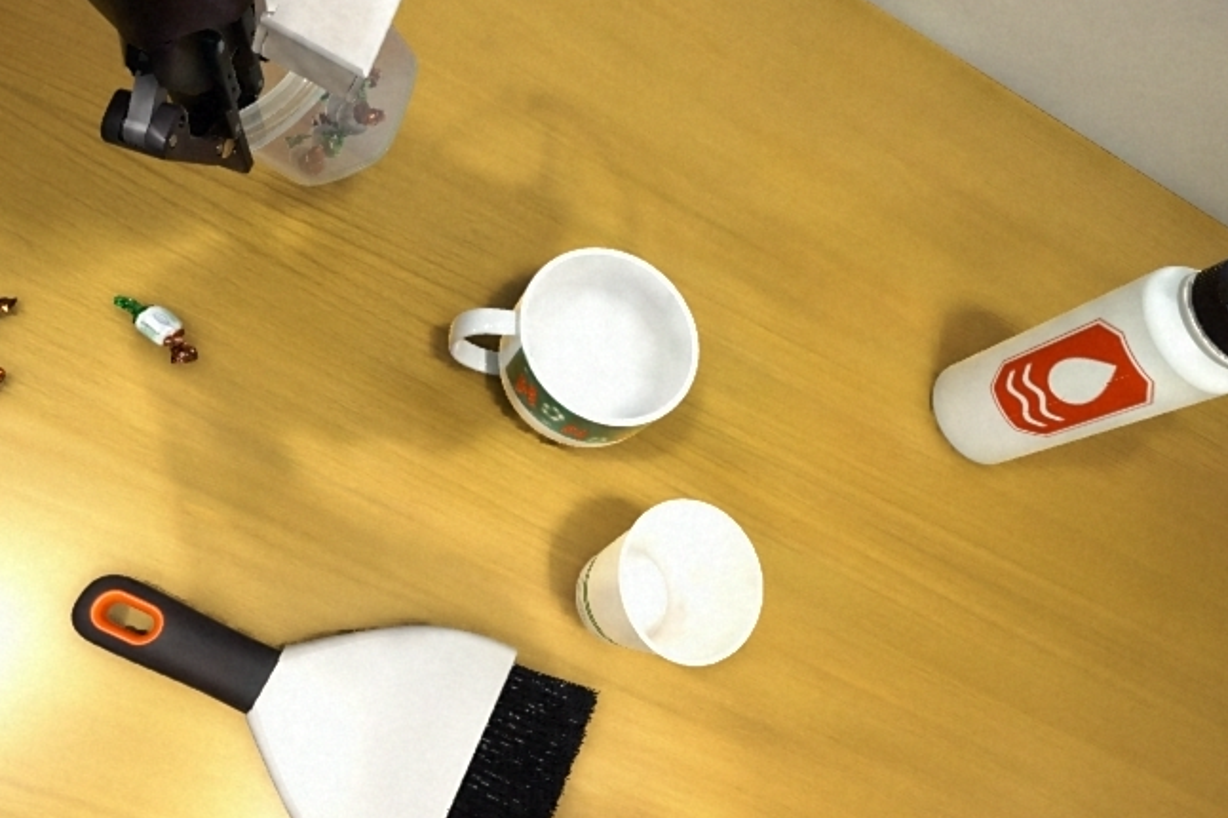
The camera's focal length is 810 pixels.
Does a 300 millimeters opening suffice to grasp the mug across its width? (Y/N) Y.
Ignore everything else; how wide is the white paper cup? 101 millimeters.
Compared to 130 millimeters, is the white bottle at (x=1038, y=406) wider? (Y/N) N.
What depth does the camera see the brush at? 455 millimeters.
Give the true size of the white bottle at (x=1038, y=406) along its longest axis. 205 millimeters.
